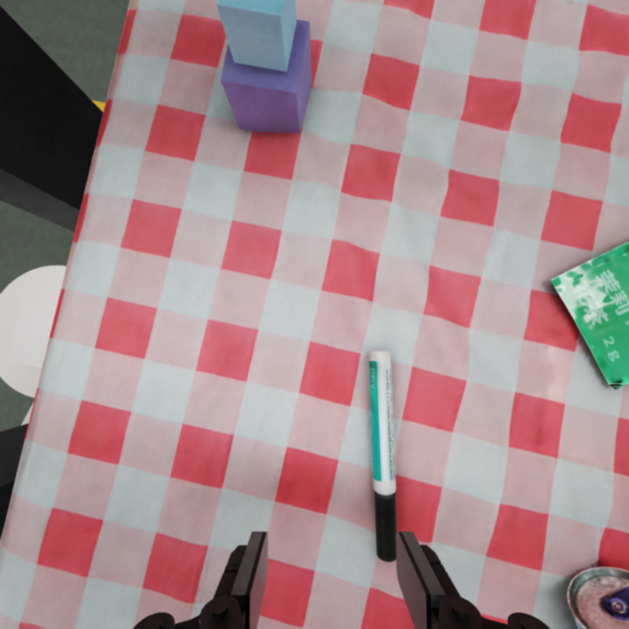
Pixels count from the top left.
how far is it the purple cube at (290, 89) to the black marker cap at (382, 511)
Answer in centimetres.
29.1 centimetres
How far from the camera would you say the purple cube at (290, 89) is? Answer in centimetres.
20.1 centimetres
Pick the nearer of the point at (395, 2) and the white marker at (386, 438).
the white marker at (386, 438)
